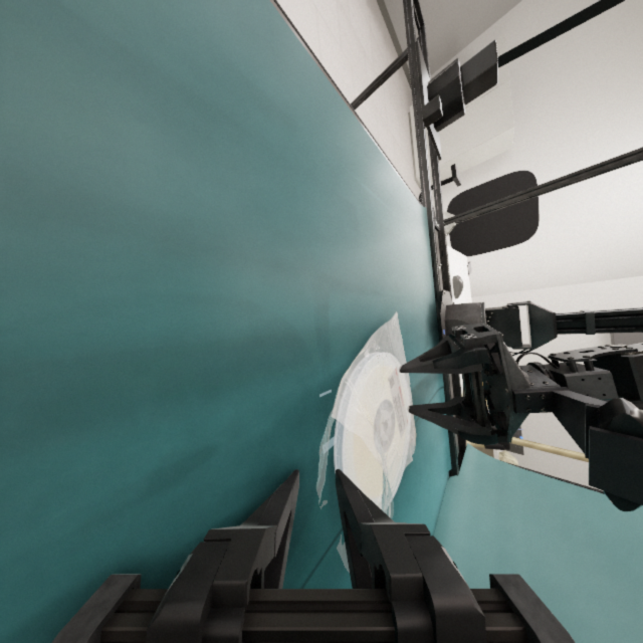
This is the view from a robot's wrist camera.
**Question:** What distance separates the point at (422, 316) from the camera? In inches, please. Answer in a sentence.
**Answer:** From the viewpoint of this photo, the point at (422, 316) is 17.1 inches away.

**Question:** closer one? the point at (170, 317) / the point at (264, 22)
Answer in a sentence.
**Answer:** Of the point at (170, 317) and the point at (264, 22), the lower depth value goes to the point at (170, 317).

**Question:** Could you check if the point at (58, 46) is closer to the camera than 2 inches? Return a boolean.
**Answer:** false

